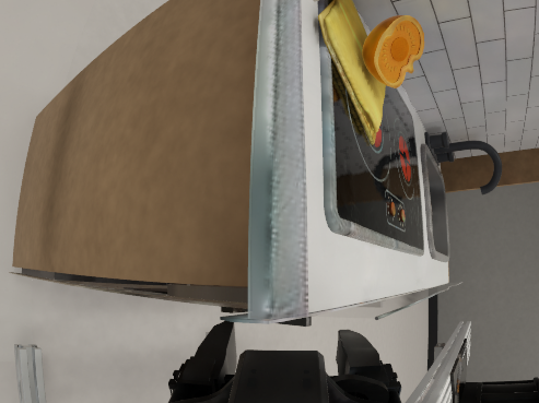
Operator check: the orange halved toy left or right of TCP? Right
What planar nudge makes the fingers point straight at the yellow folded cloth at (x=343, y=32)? 3.7 centimeters right / 17.8 centimeters up
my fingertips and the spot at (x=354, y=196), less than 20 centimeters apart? Yes
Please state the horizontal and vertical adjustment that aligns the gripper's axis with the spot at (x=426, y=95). 19.2 centimeters right / 16.8 centimeters up
